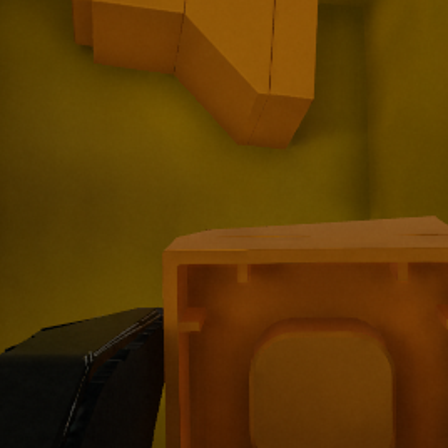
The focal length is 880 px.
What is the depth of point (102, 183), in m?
0.20
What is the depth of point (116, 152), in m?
0.20
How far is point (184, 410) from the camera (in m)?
0.08
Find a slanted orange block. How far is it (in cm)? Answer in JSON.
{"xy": [183, 22], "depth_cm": 18.1}
